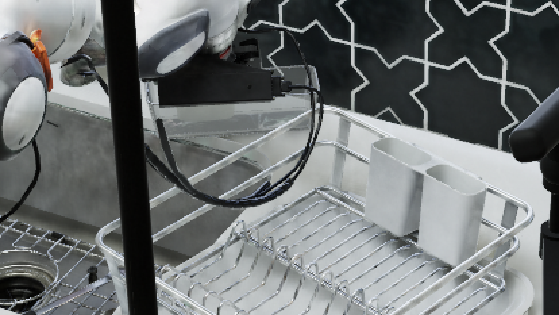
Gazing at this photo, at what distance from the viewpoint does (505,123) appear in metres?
2.177

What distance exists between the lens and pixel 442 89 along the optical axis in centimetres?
219.9

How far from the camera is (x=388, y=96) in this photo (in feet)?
7.372

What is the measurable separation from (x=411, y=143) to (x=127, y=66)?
82.8cm

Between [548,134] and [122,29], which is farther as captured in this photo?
[548,134]

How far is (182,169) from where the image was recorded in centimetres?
230.0

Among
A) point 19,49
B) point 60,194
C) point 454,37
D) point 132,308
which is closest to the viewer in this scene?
point 132,308

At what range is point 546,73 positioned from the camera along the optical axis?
2.108 metres

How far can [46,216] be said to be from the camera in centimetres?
247.1

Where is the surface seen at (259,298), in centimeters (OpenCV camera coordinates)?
(-2.3, 16.2, 195.5)

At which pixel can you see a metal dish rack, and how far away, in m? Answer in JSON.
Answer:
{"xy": [342, 141], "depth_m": 2.063}

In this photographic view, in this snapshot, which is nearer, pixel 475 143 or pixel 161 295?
pixel 161 295

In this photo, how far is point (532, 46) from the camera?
2.098m

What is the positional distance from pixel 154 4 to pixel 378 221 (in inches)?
14.54

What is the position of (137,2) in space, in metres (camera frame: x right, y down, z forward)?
(-0.156, -0.171, 1.882)

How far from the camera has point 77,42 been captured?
66.72 inches

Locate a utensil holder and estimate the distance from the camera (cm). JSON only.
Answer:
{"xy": [454, 222], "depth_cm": 190.6}

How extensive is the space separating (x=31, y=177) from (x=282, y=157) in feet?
1.430

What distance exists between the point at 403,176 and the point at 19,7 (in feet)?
1.784
